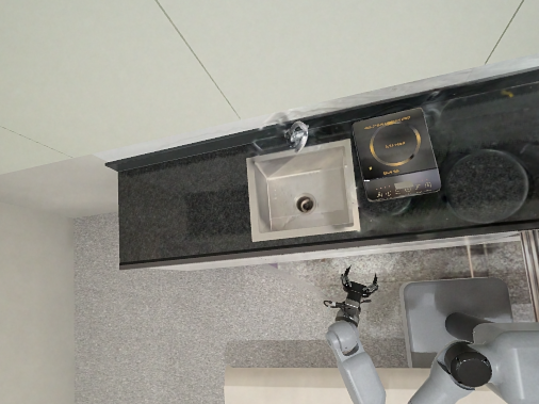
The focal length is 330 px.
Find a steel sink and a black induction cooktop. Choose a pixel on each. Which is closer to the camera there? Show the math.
Steel sink: at (336, 173), depth ≈ 163.3 cm
Black induction cooktop: at (407, 146), depth ≈ 126.5 cm
Depths: 126.5 < 163.3
Closer to the camera: black induction cooktop
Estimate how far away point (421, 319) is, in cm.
173.5
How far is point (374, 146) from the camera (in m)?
1.301
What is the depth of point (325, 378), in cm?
154.1
